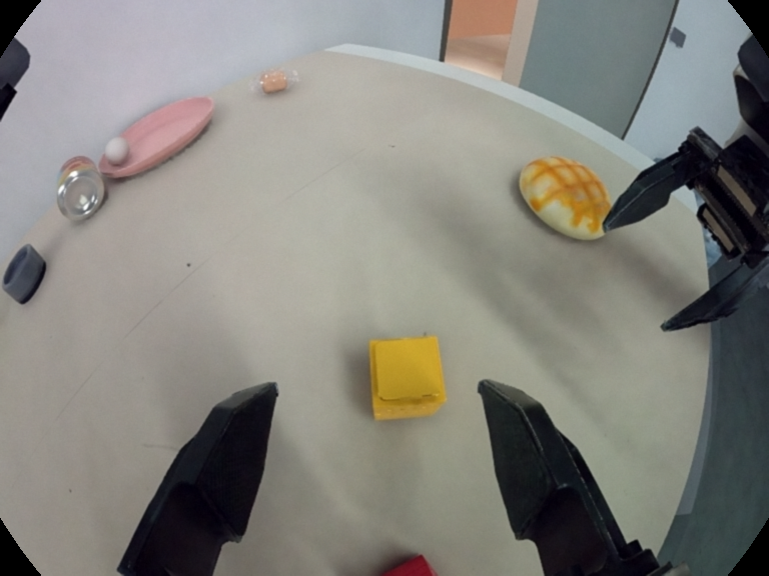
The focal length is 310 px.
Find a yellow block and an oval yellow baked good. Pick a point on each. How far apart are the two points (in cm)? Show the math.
Yellow block: pixel (399, 387), depth ≈ 12.4 cm
Oval yellow baked good: pixel (559, 178), depth ≈ 21.9 cm
Gap in the image plane ≈ 19.3 cm
Depth gap = 21.9 − 12.4 = 9.5 cm
Distance = √(gap in the image plane² + depth gap²) = √(19.3² + 9.5²) = 21.5 cm
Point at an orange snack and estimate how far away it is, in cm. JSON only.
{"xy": [265, 80], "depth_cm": 36.9}
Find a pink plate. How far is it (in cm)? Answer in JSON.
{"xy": [154, 131], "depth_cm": 35.2}
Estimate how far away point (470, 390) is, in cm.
16.5
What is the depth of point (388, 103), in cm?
35.8
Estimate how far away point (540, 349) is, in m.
0.178
